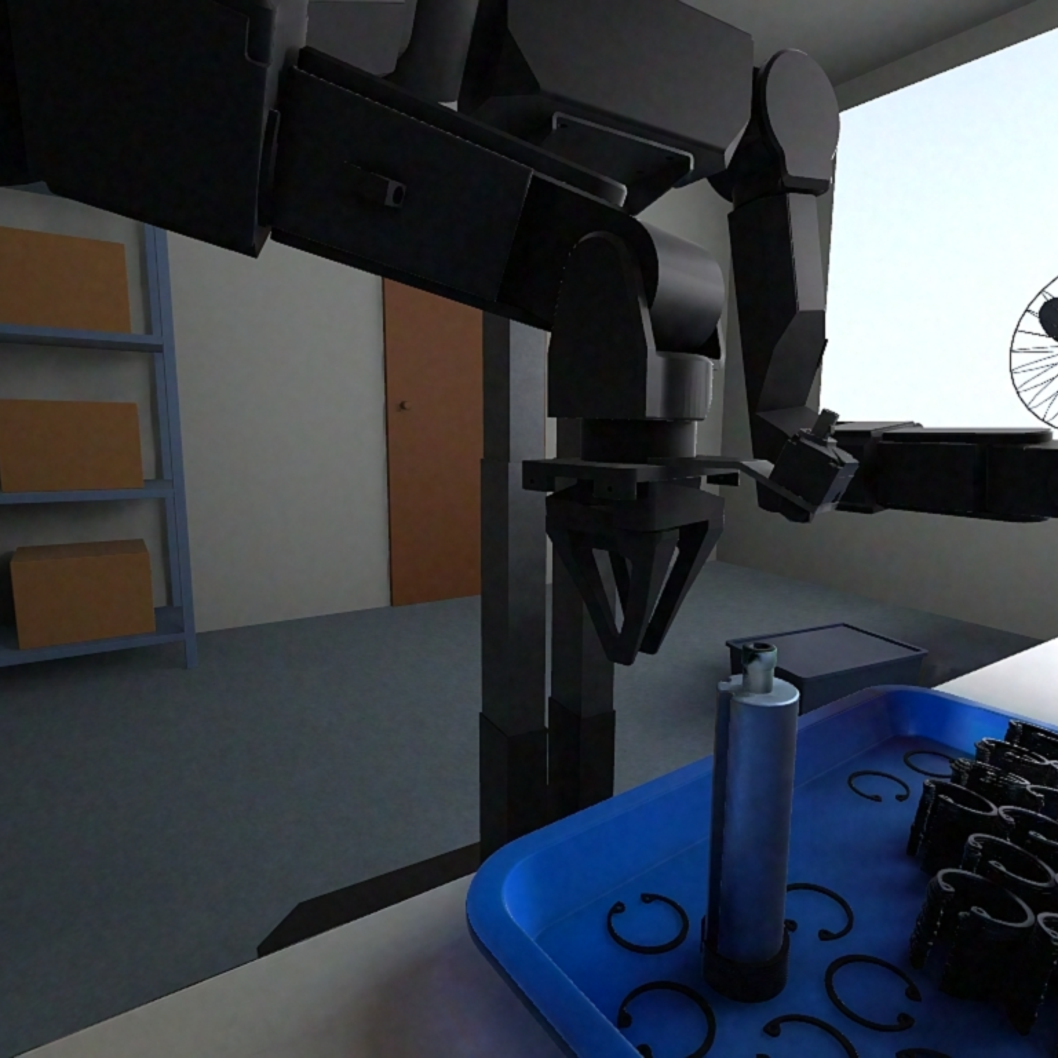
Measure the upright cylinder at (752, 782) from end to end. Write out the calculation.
True size ≈ 12.5 cm
Edge pixels: (742, 962), (760, 642)
Apparent size = √((760 - 742)² + (962 - 642)²) = 321 px
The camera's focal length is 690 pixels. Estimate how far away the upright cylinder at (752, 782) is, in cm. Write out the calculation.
Depth = focal length × true size / apparent size = 690 × 12.5 / 321 = 26.9 cm
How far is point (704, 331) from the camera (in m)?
0.337
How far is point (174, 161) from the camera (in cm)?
26.7
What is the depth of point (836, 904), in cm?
32.3
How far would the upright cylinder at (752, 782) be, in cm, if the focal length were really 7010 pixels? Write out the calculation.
Depth = focal length × true size / apparent size = 7010 × 12.5 / 321 = 273.0 cm
